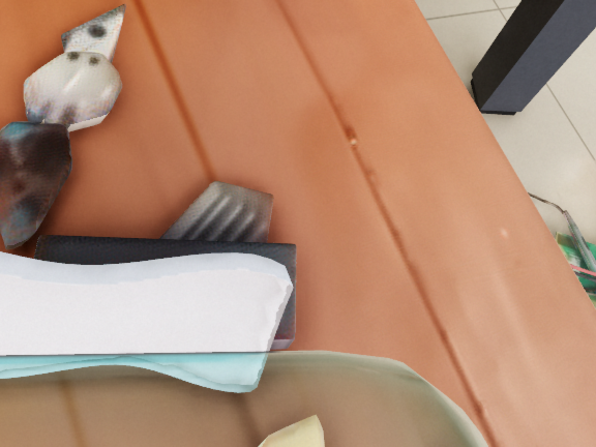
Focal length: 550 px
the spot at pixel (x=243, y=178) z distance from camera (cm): 19
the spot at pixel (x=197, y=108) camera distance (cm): 20
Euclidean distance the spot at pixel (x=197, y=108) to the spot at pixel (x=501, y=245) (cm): 12
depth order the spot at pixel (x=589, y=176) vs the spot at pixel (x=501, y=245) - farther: spot at pixel (x=589, y=176)
